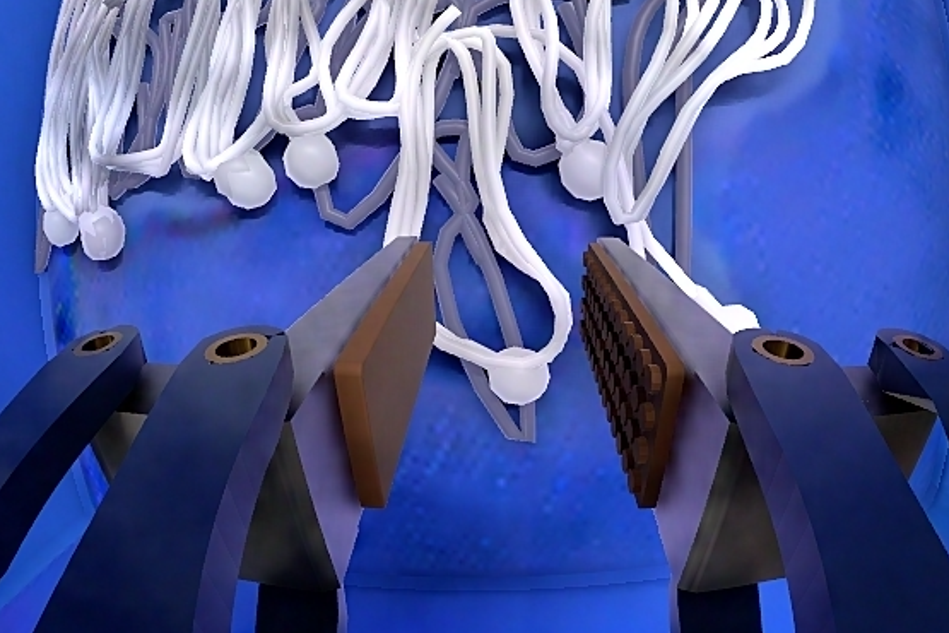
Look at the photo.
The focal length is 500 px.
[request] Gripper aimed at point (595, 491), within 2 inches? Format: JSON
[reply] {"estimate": false}
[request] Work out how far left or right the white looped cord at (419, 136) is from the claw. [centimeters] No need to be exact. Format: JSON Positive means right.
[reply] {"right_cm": -2}
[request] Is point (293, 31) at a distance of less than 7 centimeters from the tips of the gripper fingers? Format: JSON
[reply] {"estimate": false}
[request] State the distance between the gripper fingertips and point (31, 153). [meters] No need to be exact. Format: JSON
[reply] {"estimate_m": 0.19}
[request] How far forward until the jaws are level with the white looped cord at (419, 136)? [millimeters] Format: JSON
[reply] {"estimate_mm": 35}
